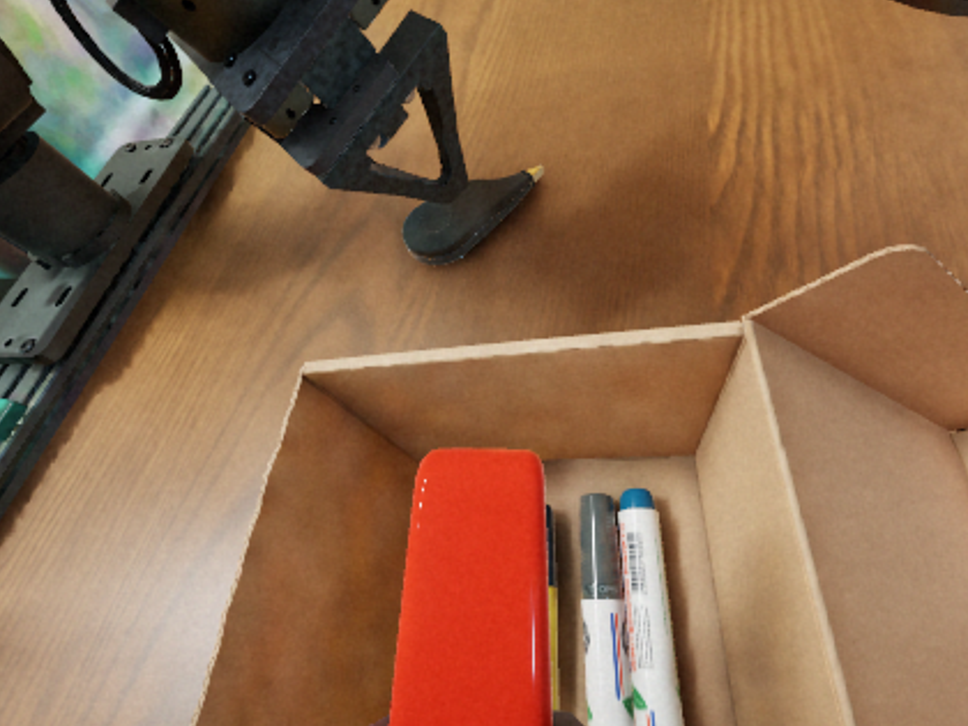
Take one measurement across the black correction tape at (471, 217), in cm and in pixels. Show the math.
True span ≈ 9.1 cm
Edge pixels: (408, 247), (534, 183)
Span in pixels = √((534 − 408)² + (247 − 183)²) = 141 px
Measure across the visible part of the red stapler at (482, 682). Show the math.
True span ≈ 2.0 cm
Edge pixels: (394, 682), (550, 682)
Span in pixels = 550 − 394 = 156 px
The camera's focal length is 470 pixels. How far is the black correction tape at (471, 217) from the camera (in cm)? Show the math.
Distance from the camera = focal length × true span / span in pixels = 470 × 9.1 / 141 = 30.3 cm
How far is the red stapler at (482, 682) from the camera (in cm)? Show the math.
Distance from the camera = focal length × true span / span in pixels = 470 × 2.0 / 156 = 6.0 cm
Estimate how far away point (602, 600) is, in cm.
17.2
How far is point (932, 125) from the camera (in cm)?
26.8
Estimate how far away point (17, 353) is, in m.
0.285
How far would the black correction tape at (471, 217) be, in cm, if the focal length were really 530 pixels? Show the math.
Distance from the camera = focal length × true span / span in pixels = 530 × 9.1 / 141 = 34.2 cm
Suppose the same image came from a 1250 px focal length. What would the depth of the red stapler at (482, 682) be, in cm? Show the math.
Distance from the camera = focal length × true span / span in pixels = 1250 × 2.0 / 156 = 16.0 cm
